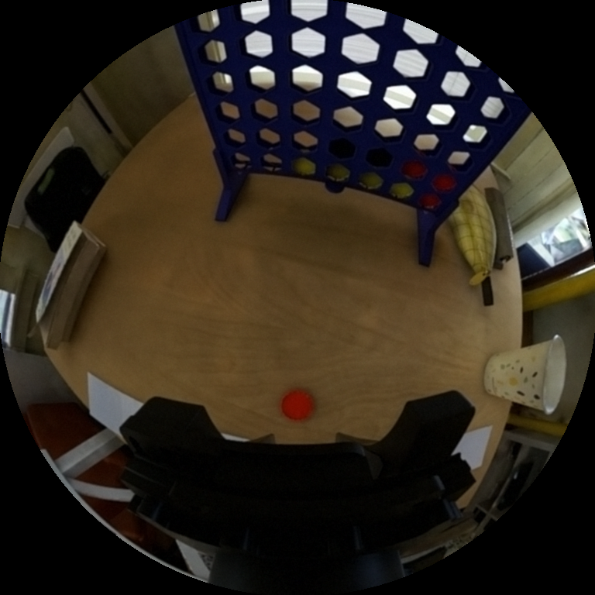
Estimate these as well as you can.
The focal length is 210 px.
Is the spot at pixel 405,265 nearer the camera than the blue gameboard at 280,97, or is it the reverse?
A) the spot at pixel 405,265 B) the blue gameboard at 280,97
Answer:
B
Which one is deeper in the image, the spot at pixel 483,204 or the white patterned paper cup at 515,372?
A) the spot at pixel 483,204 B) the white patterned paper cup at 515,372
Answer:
A
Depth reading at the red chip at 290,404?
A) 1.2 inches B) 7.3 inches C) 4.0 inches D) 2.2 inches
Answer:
B
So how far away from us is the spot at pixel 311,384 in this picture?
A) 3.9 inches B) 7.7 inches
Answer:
B
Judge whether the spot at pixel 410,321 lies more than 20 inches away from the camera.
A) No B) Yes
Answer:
A
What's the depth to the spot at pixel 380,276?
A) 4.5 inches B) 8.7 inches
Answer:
B
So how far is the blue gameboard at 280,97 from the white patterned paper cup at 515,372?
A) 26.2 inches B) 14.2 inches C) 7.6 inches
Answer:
B
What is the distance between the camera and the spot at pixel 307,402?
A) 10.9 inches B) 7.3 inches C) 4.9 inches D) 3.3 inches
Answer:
B
